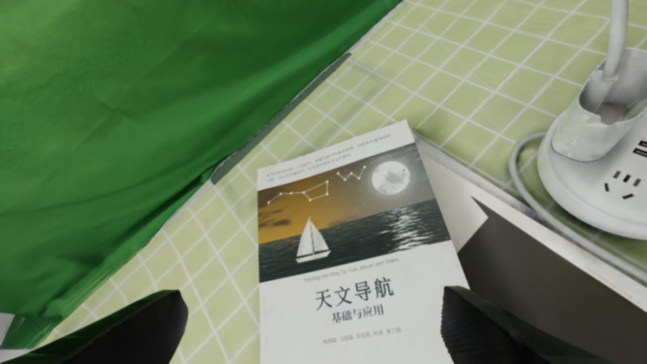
### what depth is point [253, 111] at
Give it in mm.
I'd estimate 432 millimetres.

### In this image, is point [598, 91] over 500 millimetres away from the camera?
No.

### So is the grey power cord at [619, 260] further from the camera than 400 millimetres, would you say?
No.

### How far do you reckon point [598, 91] is from the grey power cord at [619, 260], in mm?
The distance is about 128 millimetres.

### Please tell me the depth of point [499, 259] as seen from the camera. Give it in mm.
Close to 251 millimetres.

### Find the distance between point [554, 226] and the camera. Give it in mm.
It's 242 millimetres away.

